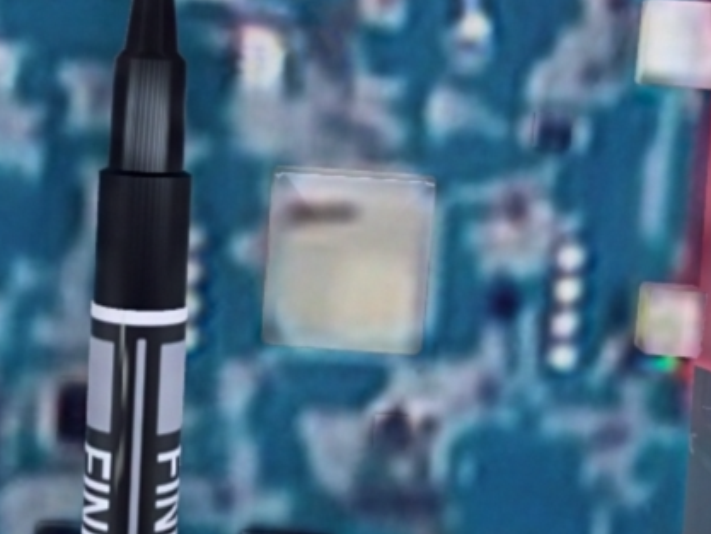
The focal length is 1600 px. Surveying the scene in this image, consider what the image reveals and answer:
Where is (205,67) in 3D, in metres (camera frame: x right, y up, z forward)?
(-0.016, 0.021, 0.166)

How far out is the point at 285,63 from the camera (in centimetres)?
16.6

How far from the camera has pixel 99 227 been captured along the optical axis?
16.1 centimetres

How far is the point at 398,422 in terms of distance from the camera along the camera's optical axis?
0.171 metres

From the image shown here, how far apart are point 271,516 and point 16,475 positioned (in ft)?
0.092

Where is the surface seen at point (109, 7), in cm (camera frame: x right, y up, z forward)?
(-2.5, 2.7, 16.4)

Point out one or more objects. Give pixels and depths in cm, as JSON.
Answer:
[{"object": "black marker pen", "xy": [125, 333], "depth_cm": 16.0}]

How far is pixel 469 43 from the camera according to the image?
16.7cm

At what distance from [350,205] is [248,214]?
0.036ft

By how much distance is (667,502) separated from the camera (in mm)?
176

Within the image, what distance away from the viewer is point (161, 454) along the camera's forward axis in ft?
0.534

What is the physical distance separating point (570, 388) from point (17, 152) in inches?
2.52

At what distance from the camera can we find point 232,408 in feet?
0.562

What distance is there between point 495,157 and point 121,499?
53 millimetres

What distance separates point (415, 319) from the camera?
0.556 feet
